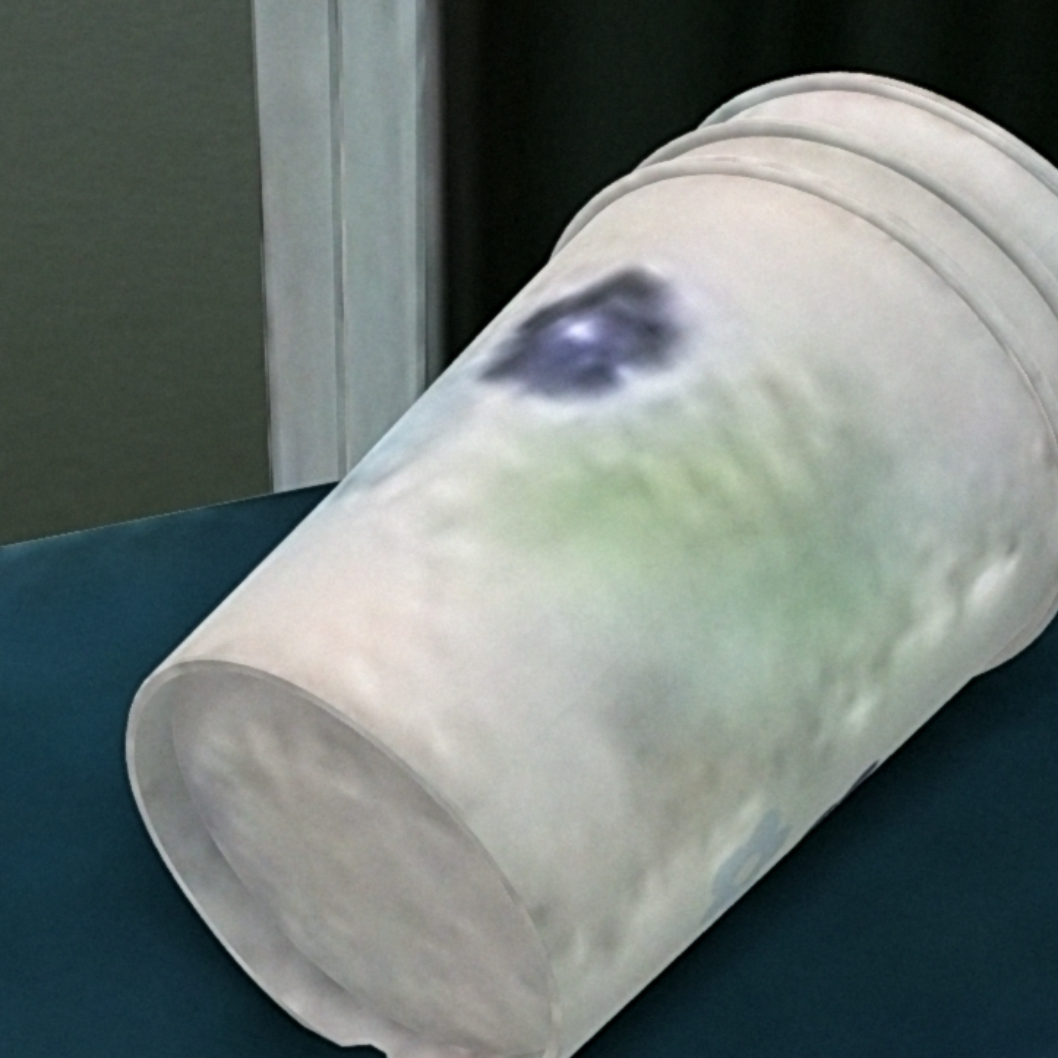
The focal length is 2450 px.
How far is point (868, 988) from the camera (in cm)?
24.8
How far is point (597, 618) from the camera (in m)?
0.218
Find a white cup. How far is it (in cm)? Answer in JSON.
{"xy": [555, 676], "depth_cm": 21.4}
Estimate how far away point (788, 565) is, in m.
0.229
